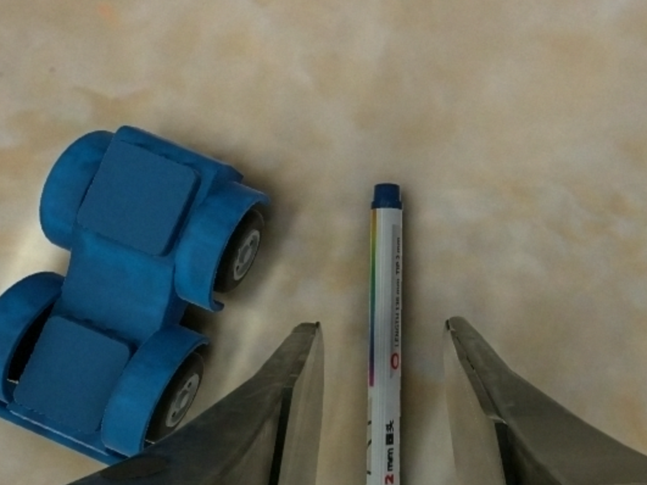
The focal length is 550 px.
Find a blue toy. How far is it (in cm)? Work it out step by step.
Pixel: (167, 234)
Endpoints: (50, 439), (181, 145)
Size in the image = √((181 − 50)² + (439 − 145)²) = 322 px
Real size ≈ 9.2 cm
Distance from the camera = focal length × real size ÷ size in the image = 550 × 9.2 ÷ 322 = 15.7 cm
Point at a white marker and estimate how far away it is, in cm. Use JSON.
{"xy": [386, 360], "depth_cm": 16.8}
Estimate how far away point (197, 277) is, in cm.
15.1
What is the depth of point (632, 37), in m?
0.19
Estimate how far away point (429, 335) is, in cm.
17.9
